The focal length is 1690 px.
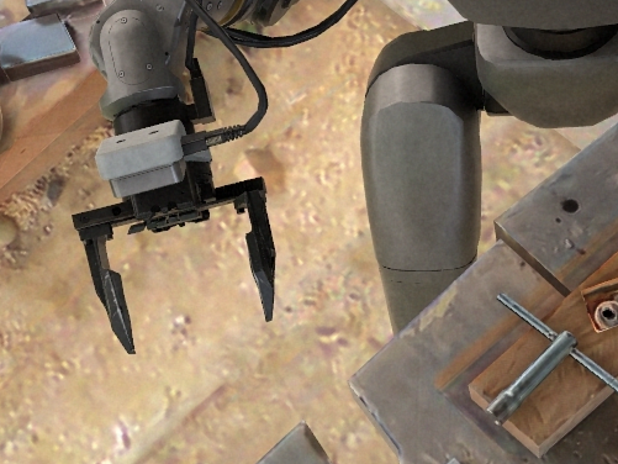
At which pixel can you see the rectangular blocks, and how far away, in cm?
(43, 47), 214.6 cm

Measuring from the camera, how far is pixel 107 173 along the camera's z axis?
0.951m

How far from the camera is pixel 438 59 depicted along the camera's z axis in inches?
53.21

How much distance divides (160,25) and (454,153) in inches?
15.13

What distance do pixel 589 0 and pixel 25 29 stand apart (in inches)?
45.21

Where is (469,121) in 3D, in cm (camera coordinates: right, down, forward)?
(12.7, -8.7, 135.0)

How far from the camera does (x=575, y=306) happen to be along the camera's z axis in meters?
1.103

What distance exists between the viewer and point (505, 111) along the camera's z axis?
1.356 metres

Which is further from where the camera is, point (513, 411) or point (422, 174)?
point (422, 174)

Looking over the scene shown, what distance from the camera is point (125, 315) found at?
102.6cm

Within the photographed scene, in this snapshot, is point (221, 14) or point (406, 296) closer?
point (221, 14)

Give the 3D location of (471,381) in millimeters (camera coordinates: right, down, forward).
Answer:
(104, 96, 1092)

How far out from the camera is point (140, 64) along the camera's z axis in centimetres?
101.8

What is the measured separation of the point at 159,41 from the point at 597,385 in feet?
1.145

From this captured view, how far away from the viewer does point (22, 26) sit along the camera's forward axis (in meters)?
2.165

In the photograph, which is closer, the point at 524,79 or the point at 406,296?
the point at 524,79

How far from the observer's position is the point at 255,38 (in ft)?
3.864

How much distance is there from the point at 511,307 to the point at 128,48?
29.9 centimetres
